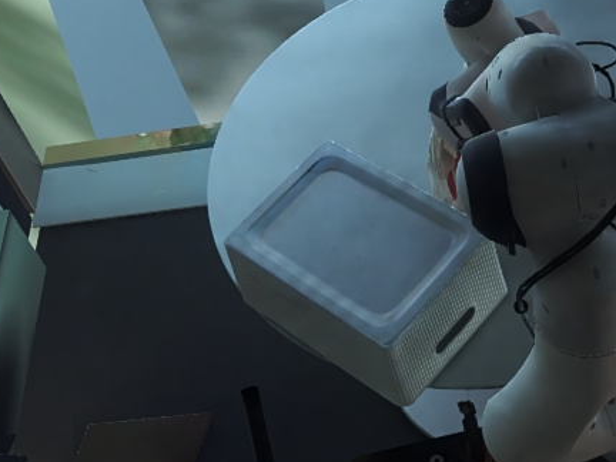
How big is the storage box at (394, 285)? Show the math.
Actual span ≈ 40.0 cm
Edge pixels: (266, 197), (470, 337)
Span in the image = √((470 − 266)² + (337 − 197)²) = 247 px
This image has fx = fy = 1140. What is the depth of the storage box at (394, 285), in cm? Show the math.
Depth = focal length × actual span ÷ span in the image = 1140 × 40.0 ÷ 247 = 184.6 cm
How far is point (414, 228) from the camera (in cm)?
180.0
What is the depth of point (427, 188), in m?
2.05
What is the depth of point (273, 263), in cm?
180.7
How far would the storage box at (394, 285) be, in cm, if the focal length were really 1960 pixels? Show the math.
Depth = focal length × actual span ÷ span in the image = 1960 × 40.0 ÷ 247 = 317.4 cm
